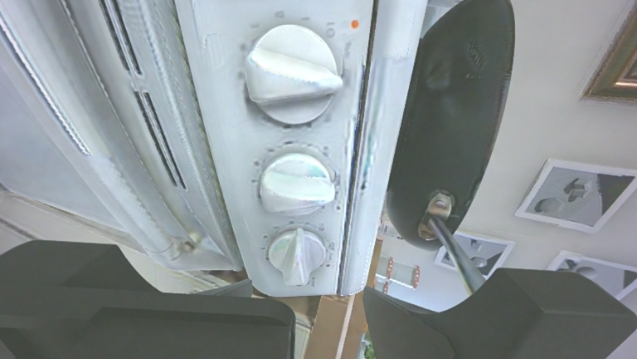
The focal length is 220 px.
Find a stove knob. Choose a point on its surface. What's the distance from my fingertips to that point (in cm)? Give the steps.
Where the fingertips would meet: pixel (308, 288), depth ≈ 14.9 cm
Stove knob: pixel (289, 95), depth ≈ 11.1 cm
Ahead = object depth - fingertip depth = 11.1 - 14.9 = -3.8 cm
Right of the fingertips ≈ -0.7 cm
Down from the fingertips ≈ -11.4 cm
Distance = sqrt(ahead^2 + right^2 + down^2) = sqrt((-3.8)^2 + (-0.7)^2 + (-11.4)^2) = 12.0 cm
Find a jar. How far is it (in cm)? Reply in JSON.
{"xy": [409, 272], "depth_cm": 82.6}
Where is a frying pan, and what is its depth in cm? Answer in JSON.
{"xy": [440, 109], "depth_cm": 17.5}
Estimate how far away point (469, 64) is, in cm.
16.3
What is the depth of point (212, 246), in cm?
24.0
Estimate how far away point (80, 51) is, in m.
0.151
